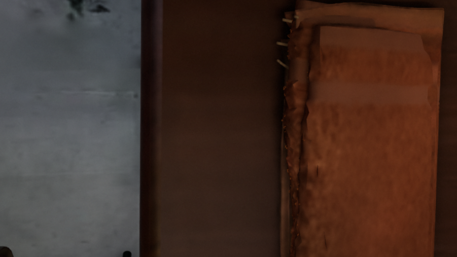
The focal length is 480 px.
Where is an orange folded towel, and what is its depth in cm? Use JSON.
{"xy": [330, 141], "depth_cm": 22.7}
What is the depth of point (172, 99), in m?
0.223
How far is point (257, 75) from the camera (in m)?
0.233
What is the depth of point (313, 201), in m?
0.226
